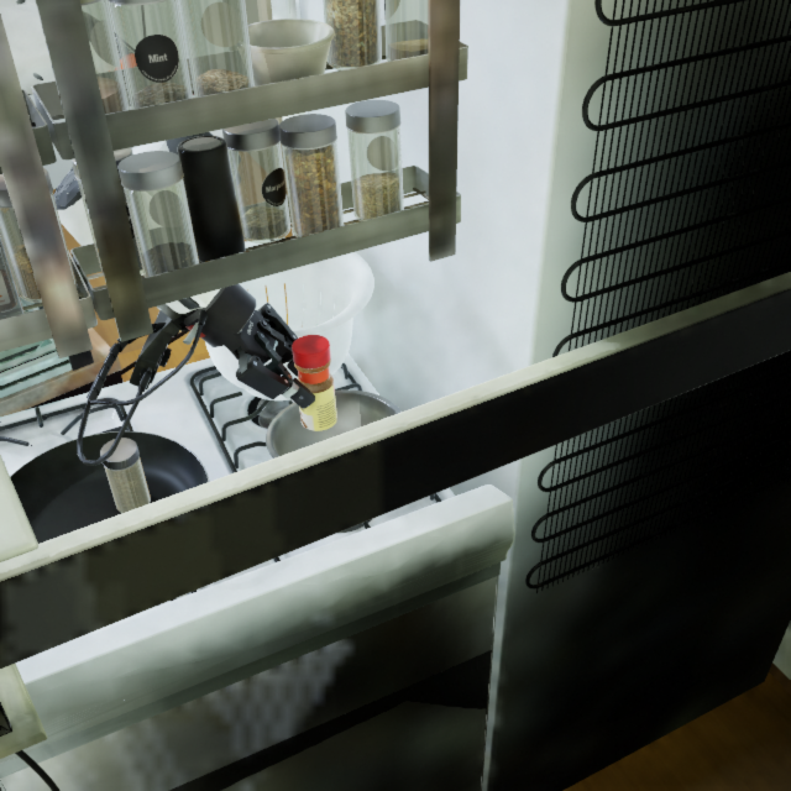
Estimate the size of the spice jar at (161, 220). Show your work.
Real size ≈ 6.2 cm
Opposite edges: (155, 190), (172, 270)
Apparent size = √((172 - 155)² + (270 - 190)²) = 82 px
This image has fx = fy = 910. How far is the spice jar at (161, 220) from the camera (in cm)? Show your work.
Distance = focal length × real size / apparent size = 910 × 6.2 / 82 = 68.8 cm
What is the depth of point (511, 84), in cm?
89.1
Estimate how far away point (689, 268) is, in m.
1.058
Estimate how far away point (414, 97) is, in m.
1.080
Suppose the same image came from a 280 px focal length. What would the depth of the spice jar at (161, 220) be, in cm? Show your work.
Distance = focal length × real size / apparent size = 280 × 6.2 / 82 = 21.2 cm
